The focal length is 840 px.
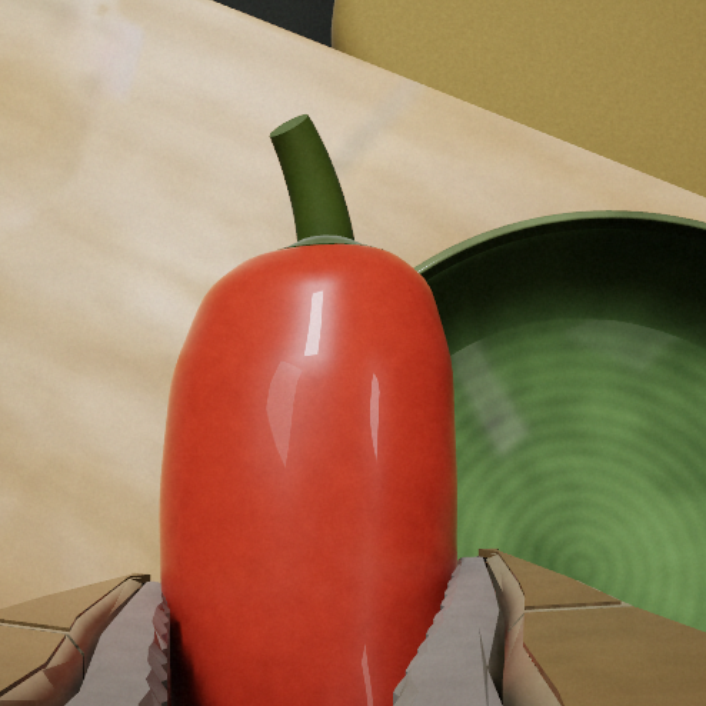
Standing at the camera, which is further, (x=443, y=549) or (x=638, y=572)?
(x=638, y=572)

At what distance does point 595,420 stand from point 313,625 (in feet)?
0.571

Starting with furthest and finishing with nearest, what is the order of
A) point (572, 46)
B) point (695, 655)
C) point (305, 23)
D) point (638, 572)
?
point (305, 23) → point (572, 46) → point (638, 572) → point (695, 655)

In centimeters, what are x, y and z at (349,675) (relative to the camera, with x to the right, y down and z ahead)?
(0.0, 4.1, 10.8)

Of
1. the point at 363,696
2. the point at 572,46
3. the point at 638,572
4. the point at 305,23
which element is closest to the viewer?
the point at 363,696

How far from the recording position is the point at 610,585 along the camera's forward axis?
0.256 metres

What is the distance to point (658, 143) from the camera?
69.7cm

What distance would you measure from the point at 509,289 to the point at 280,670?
0.163m

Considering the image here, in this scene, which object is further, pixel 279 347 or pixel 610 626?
pixel 279 347

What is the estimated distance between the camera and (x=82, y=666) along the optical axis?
83mm

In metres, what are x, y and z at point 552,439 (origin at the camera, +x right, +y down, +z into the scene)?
(0.062, 0.027, 0.262)

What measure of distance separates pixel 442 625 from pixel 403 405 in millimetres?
39

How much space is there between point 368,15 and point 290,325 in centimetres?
67.5

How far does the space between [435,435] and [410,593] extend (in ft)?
0.072

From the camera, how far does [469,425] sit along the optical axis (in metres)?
0.259

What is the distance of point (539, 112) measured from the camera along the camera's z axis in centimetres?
70.3

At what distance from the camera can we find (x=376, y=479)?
0.112 meters

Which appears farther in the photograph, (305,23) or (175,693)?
(305,23)

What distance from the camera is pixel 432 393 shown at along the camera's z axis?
12.0 cm

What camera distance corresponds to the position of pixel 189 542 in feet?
0.381

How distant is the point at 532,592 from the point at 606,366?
17.9cm

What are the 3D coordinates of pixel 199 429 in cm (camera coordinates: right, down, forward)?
(-2.2, 1.1, 11.8)

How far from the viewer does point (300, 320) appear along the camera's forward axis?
4.62 inches
